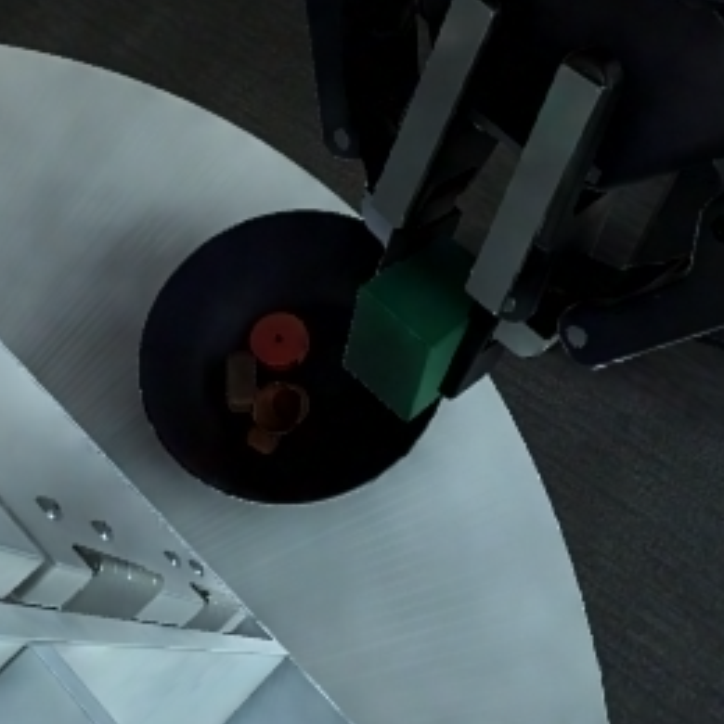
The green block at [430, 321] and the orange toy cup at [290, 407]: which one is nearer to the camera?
The green block is closer to the camera.

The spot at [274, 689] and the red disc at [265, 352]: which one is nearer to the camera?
The spot at [274, 689] is closer to the camera.

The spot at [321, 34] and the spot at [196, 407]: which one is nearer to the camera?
The spot at [321, 34] is closer to the camera.

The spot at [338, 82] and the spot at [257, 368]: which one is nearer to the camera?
The spot at [338, 82] is closer to the camera.

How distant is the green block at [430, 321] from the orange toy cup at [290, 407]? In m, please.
Estimated: 0.344 m.

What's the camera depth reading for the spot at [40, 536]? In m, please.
About 0.179 m.

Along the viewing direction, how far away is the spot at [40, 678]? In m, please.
0.160 m or so.

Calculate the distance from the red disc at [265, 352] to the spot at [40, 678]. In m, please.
Best guess: 0.392 m.

